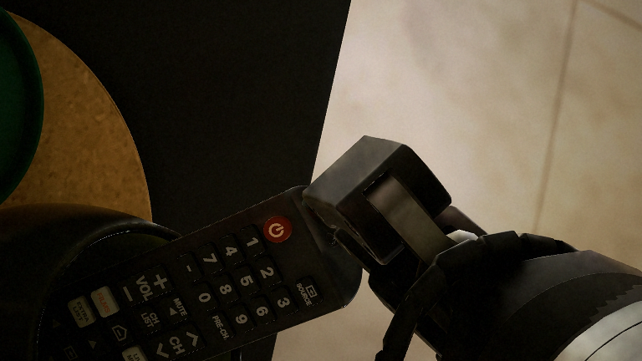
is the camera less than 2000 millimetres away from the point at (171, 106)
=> yes
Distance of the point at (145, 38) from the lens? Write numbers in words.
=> nine hundred seventy-two millimetres
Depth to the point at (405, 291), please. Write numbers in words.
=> seven hundred one millimetres
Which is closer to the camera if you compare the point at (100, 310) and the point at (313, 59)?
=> the point at (100, 310)
